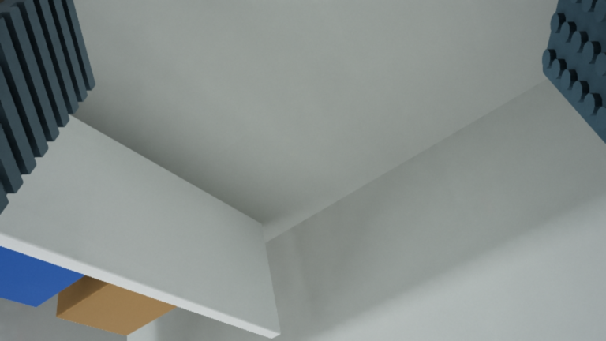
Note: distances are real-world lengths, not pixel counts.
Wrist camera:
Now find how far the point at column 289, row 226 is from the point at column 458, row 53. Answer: 39.3 cm.
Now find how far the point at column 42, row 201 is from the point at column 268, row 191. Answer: 35.0 cm.
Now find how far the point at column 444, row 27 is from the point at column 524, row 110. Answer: 19.2 cm.
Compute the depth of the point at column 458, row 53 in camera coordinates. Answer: 67.3 cm.
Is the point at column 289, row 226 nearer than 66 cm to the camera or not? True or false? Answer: False.
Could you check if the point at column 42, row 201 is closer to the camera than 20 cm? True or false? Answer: False.
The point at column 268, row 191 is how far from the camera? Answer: 81.2 cm.
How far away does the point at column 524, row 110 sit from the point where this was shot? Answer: 74.1 cm.
